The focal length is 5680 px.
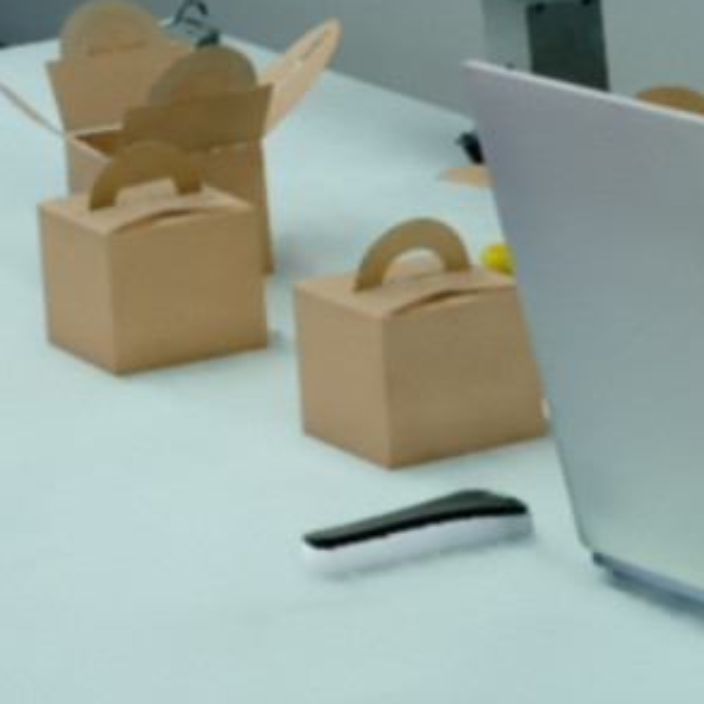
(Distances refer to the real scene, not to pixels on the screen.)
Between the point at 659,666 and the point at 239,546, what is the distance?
1.003 feet

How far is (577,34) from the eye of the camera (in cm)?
320.4

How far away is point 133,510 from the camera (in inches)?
114.36

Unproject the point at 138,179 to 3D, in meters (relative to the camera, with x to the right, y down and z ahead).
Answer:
(-0.125, -0.101, 3.315)

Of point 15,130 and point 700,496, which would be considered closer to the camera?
point 700,496

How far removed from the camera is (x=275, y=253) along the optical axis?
340.9 cm

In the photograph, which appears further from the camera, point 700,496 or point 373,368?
point 373,368

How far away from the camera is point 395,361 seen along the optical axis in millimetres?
2926

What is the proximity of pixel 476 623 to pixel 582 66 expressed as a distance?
60.3 centimetres

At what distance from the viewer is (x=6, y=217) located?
11.636 ft

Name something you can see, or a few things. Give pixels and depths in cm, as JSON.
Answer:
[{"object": "brown paper box", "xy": [222, 94], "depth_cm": 329.7}]

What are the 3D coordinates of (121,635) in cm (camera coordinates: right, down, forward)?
(-11.0, 13.5, 270.4)

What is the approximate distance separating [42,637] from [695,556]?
1.037 feet

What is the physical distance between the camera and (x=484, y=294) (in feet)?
9.684

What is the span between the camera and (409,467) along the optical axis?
2.946m

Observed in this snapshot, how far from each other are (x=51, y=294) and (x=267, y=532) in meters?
0.408

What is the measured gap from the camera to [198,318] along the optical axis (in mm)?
3170
